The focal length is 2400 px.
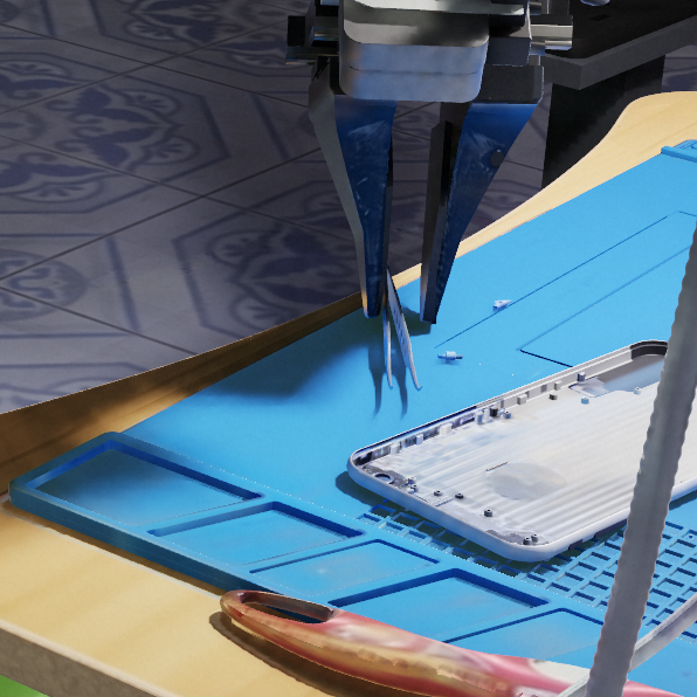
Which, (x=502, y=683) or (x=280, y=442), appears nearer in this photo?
(x=502, y=683)

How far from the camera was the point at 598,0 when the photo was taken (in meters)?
0.794

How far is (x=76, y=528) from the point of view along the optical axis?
684 millimetres

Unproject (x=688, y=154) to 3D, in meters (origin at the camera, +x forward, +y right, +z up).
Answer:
(1.022, 0.144, 0.082)

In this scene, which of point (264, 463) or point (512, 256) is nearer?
point (264, 463)

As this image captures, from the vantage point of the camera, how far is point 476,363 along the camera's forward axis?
2.658 feet

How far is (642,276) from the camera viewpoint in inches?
35.17

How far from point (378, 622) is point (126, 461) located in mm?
127

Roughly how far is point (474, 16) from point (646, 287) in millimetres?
221

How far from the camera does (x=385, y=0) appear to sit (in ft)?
2.245

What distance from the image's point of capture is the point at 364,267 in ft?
2.671

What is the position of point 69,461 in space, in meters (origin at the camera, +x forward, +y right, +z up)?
(0.713, -0.083, -0.034)

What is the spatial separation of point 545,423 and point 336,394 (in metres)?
0.069

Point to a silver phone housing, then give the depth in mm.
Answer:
(552, 461), 738 mm

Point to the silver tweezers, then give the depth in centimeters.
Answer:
(397, 308), 82.5 centimeters

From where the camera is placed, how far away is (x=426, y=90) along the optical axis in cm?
69.3

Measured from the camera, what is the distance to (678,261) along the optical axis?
35.85 inches

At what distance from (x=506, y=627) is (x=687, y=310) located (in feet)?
0.580

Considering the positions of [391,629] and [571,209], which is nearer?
[391,629]
